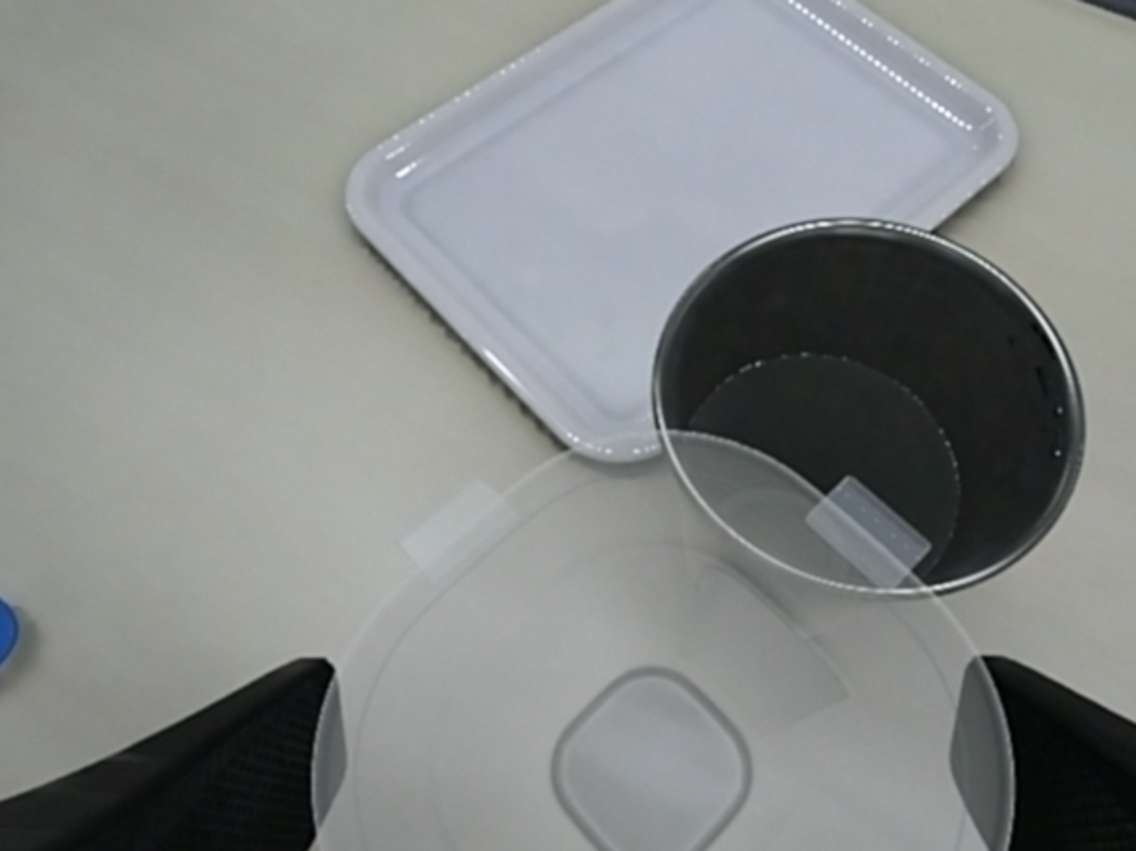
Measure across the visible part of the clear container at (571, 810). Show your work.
Actual span ≈ 8.2 cm
Opposite edges: (314, 755), (1013, 776)
Span in the image = √((1013 − 314)² + (776 − 755)²) = 699 px
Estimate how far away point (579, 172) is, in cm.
32.8
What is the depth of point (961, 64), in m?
0.356
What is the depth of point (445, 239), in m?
0.315
